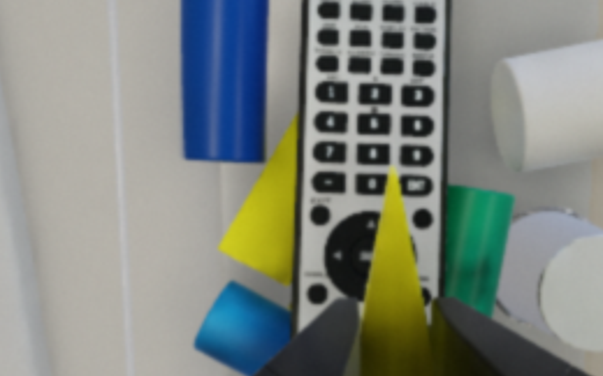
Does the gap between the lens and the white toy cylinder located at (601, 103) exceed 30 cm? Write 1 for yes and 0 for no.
0

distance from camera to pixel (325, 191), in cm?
19 cm

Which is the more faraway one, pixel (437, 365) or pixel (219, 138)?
pixel (219, 138)

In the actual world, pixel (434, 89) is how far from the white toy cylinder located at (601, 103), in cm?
5 cm

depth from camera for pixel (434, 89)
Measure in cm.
19 cm

